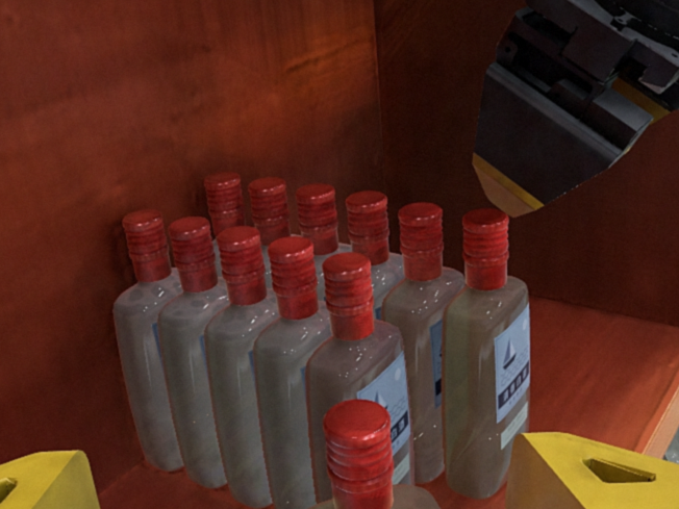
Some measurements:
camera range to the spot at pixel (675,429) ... 54.1 cm.
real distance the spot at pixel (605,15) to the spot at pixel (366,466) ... 18.6 cm.
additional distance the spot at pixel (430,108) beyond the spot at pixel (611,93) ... 32.0 cm.
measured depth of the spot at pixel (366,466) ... 26.2 cm.
